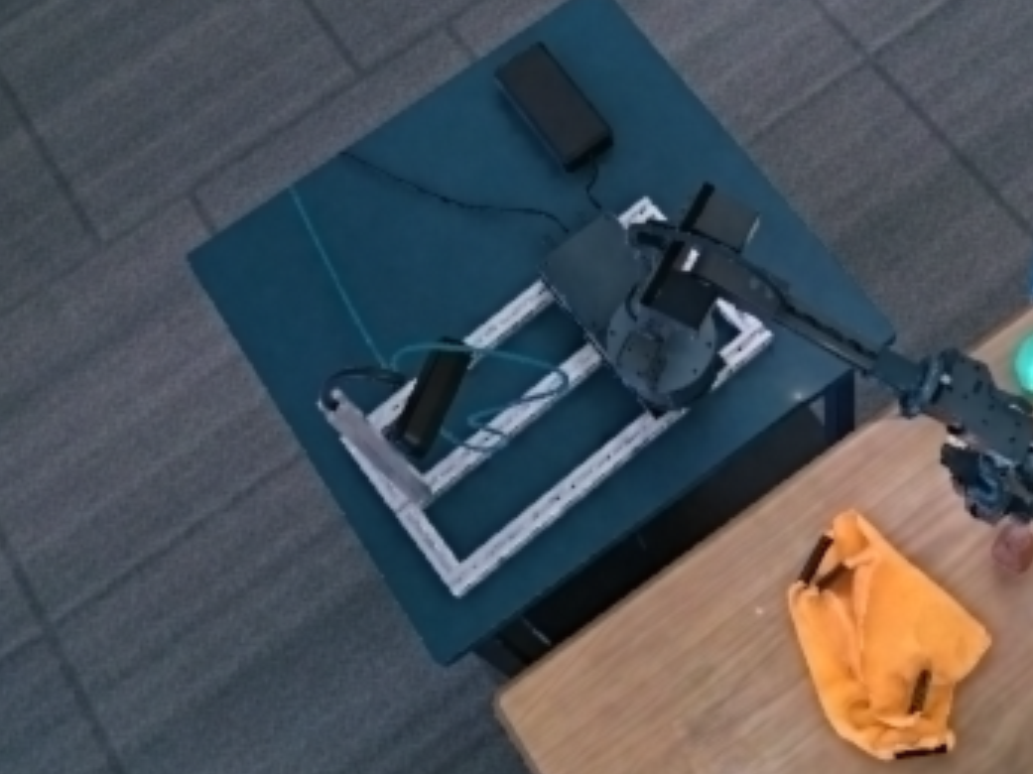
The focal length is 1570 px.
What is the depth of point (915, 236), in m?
2.363
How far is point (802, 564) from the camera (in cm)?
142.5
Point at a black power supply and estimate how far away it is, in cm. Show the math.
Position in the image: (561, 135)
Endpoints: (513, 56), (594, 157)
Span in pixels = √((594 − 513)² + (157 − 56)²) = 129 px
Actual span ≈ 14.2 cm
Distance = focal length × actual span ÷ span in pixels = 1570 × 14.2 ÷ 129 = 172.8 cm
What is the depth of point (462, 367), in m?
1.161
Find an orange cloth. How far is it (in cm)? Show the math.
Position in the image: (888, 626)
Endpoints: (797, 577), (949, 713)
Span in pixels = √((949 − 797)² + (713 − 577)²) = 204 px
Actual span ≈ 17.0 cm
Distance = focal length × actual span ÷ span in pixels = 1570 × 17.0 ÷ 204 = 130.8 cm
